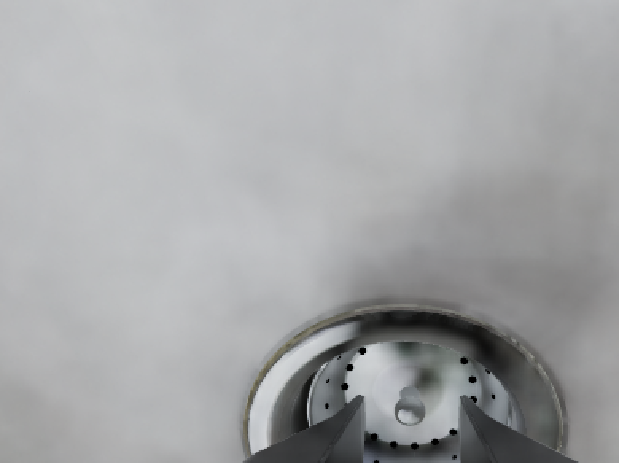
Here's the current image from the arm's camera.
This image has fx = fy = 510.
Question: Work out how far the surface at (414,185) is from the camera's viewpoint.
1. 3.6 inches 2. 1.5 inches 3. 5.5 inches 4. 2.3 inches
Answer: 3

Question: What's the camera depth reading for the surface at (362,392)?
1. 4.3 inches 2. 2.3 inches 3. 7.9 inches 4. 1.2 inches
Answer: 3

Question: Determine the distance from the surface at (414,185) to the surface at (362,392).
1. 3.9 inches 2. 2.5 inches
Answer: 1

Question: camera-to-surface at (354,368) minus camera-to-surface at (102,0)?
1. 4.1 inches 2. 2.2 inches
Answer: 2

